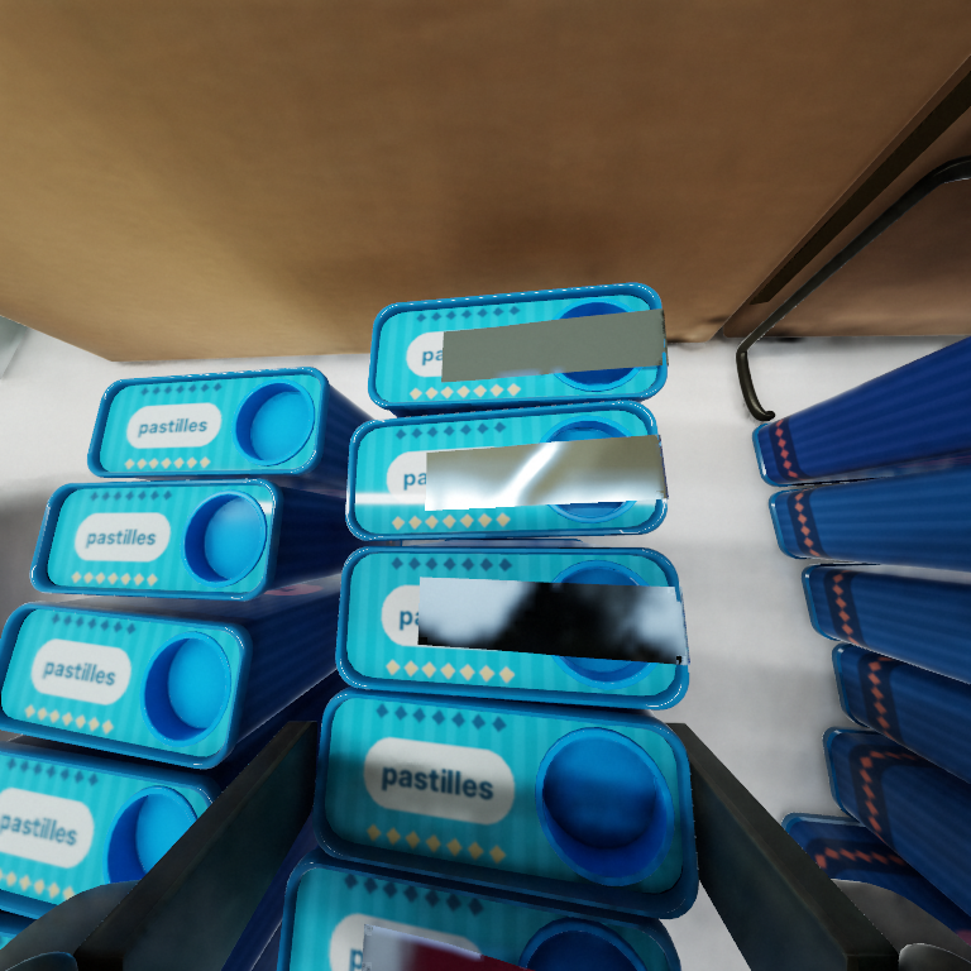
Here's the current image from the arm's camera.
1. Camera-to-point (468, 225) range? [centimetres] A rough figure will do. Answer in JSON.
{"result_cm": 11}
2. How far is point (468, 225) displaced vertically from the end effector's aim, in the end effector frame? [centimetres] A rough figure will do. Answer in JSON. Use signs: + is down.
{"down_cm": -17}
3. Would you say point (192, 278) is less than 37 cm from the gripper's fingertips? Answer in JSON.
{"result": true}
